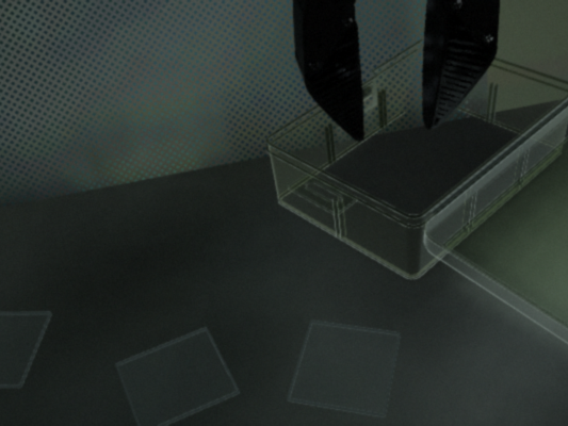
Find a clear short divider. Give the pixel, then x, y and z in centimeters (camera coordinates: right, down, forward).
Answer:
[355,360], at (3.6, 7.4, 37.4)

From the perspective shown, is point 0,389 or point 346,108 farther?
point 0,389

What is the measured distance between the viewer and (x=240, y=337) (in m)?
0.394

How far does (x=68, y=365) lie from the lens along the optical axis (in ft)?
1.281

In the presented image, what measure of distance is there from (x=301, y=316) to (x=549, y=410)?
0.131m

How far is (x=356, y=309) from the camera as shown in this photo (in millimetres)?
401

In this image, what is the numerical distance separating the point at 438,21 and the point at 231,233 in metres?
0.184

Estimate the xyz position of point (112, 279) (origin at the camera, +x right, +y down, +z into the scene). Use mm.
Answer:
(-101, 39, 437)

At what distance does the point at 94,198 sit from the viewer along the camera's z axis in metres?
0.498

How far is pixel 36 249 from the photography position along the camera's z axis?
18.26 inches

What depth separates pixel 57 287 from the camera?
1.432ft

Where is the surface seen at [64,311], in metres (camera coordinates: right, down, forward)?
(-0.124, 0.056, 0.421)

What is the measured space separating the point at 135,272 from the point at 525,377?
223 mm

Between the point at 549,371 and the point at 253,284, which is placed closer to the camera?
the point at 549,371

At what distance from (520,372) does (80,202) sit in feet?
0.971

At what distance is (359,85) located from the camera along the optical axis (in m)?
0.350

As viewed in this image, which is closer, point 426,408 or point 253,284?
point 426,408

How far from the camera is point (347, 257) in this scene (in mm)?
432
